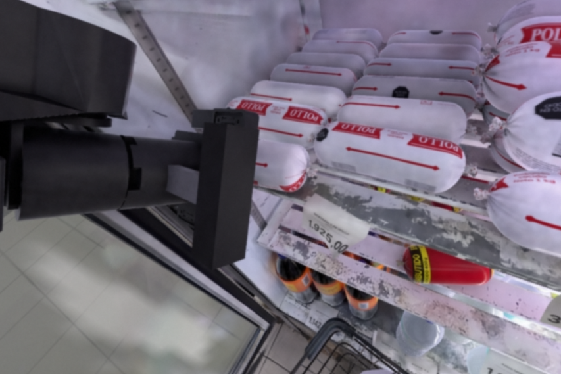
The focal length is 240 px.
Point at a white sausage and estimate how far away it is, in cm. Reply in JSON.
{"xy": [286, 173], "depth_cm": 28.7}
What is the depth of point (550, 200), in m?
0.192
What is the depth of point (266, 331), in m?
0.802
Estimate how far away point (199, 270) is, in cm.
47.6
